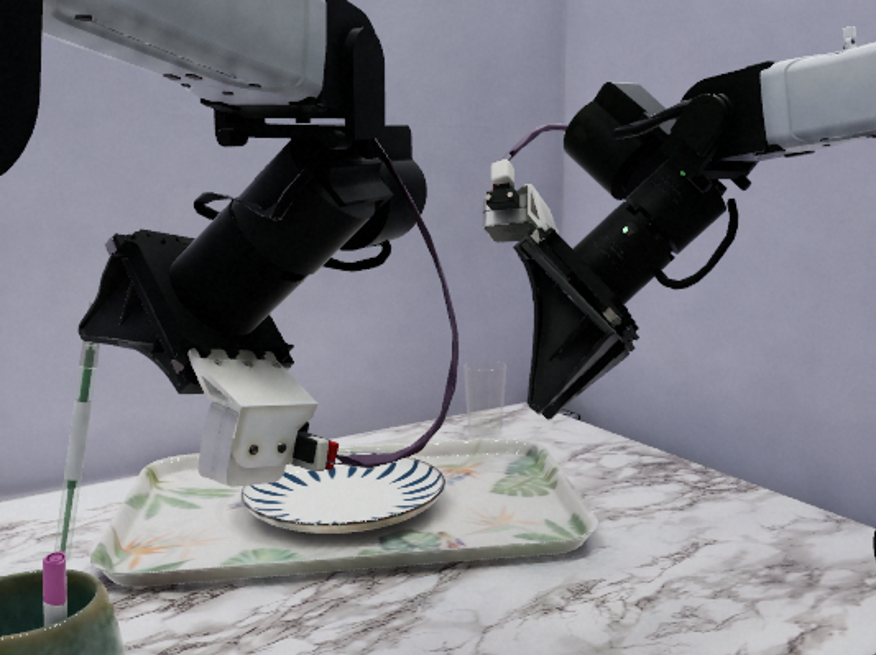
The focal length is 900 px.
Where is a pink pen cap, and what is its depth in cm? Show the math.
Position in the image: (51, 568)
Edge pixels: (55, 551), (55, 605)
Apparent span = 605 - 551 = 54 px
Physical span: about 3.3 cm
Depth = focal length * physical span / apparent span = 900 * 3.3 / 54 = 55.0 cm
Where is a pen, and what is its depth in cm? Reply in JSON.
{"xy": [68, 490], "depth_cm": 56.0}
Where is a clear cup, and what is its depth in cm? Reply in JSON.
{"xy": [484, 381], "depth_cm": 115.3}
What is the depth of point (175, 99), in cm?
99.9
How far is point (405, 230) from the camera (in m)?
0.565
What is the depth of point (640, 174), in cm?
67.6
